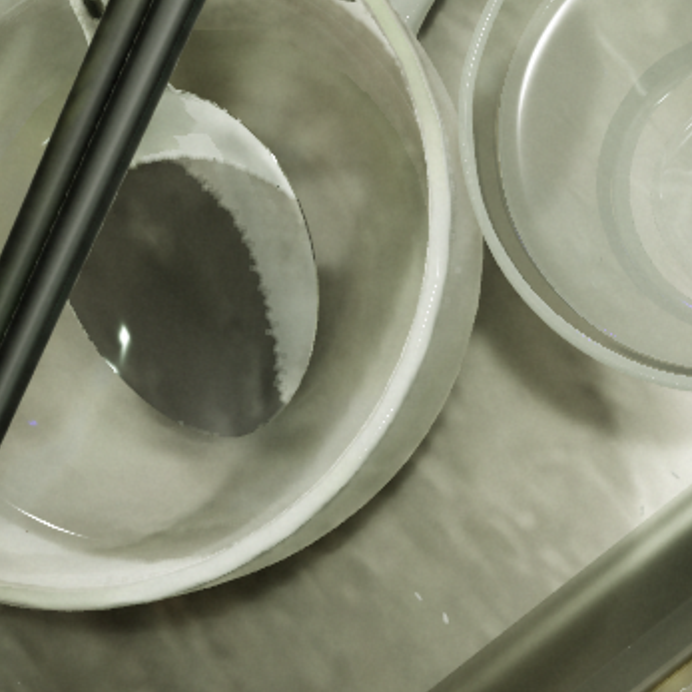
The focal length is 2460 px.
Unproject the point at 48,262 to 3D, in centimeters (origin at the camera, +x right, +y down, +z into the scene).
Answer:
(-4.1, -1.2, 34.4)

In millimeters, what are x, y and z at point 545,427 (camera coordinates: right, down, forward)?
(33, 14, 414)

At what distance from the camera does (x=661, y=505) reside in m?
0.409

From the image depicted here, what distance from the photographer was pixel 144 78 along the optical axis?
343 mm

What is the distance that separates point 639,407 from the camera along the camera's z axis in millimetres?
410

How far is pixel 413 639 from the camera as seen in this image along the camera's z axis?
0.415 metres

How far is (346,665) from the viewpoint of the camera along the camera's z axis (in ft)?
1.368

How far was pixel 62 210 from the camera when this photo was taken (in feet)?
1.132

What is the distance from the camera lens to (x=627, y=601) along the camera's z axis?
40.6 cm

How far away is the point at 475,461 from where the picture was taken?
16.36 inches

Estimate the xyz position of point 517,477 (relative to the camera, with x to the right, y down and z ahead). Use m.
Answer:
(0.029, 0.022, 0.414)

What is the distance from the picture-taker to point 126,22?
345mm
